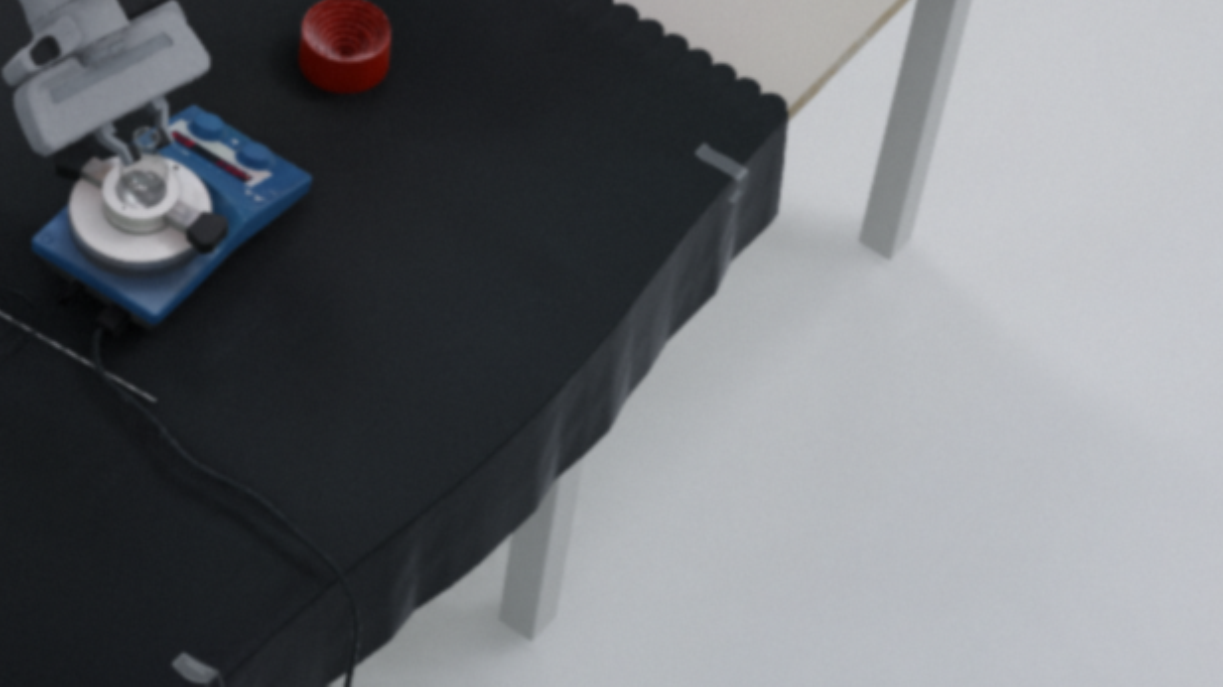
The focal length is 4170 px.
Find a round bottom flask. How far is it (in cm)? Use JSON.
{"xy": [155, 167], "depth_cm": 414.5}
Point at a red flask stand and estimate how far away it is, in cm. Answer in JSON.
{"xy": [354, 42], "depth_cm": 447.5}
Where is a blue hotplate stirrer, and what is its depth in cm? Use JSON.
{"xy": [243, 189], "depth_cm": 427.5}
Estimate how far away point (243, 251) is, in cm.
429.4
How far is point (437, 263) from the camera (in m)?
4.310
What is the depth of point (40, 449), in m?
4.105
